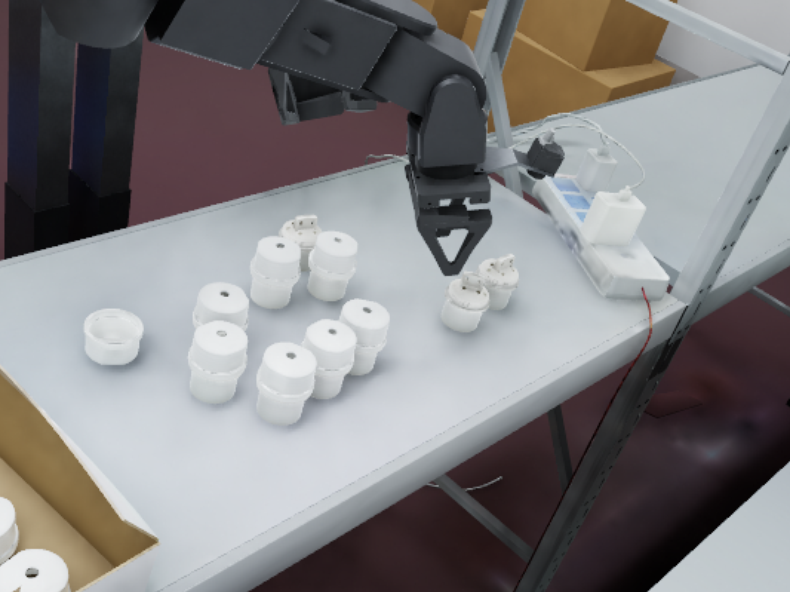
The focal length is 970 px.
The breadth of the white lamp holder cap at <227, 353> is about 4.8 cm.
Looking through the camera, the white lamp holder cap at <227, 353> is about 81.2 cm away.
